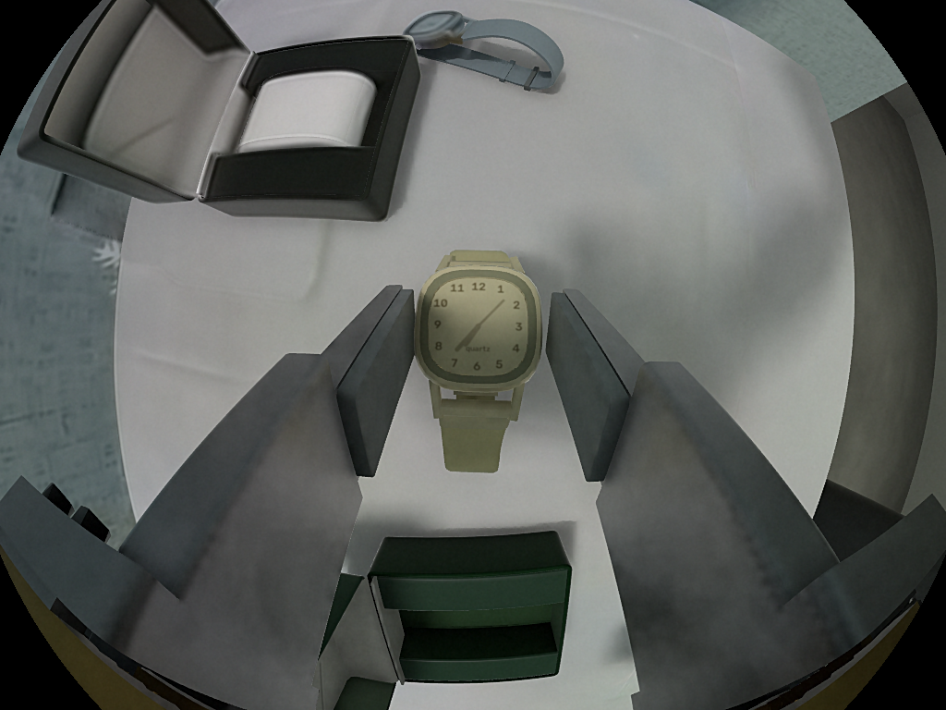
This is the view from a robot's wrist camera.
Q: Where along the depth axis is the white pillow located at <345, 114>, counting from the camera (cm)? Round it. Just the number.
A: 13
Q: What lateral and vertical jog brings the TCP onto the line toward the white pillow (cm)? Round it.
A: left 6, up 7
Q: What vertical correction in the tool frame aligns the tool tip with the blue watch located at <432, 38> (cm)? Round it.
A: up 12
